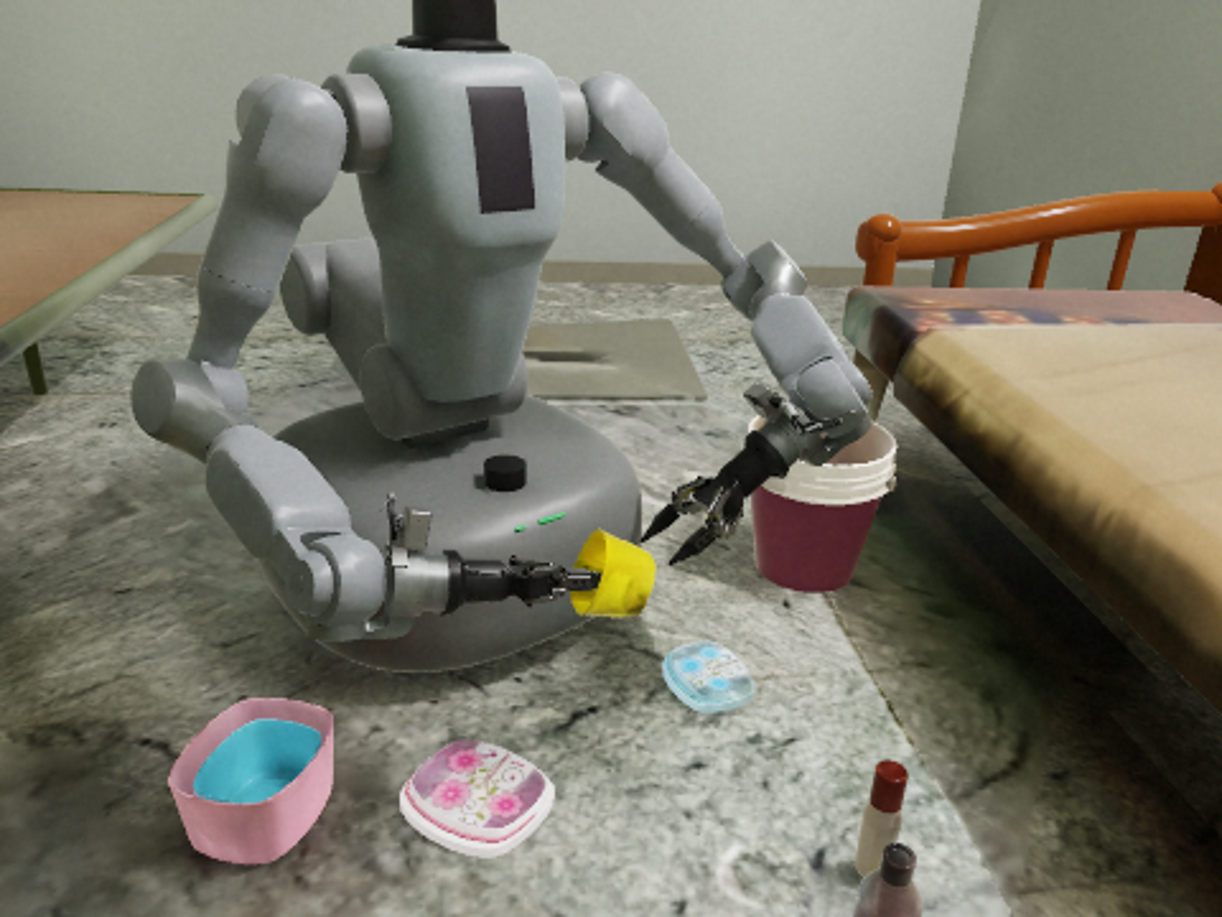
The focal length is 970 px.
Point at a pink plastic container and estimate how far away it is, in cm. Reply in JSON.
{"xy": [286, 824], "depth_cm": 106.9}
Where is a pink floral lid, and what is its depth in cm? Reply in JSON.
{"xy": [495, 811], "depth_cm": 113.7}
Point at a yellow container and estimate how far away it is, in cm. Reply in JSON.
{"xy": [627, 584], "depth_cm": 112.8}
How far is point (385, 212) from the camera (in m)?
1.199
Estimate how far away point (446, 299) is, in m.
1.245
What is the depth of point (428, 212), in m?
1.164
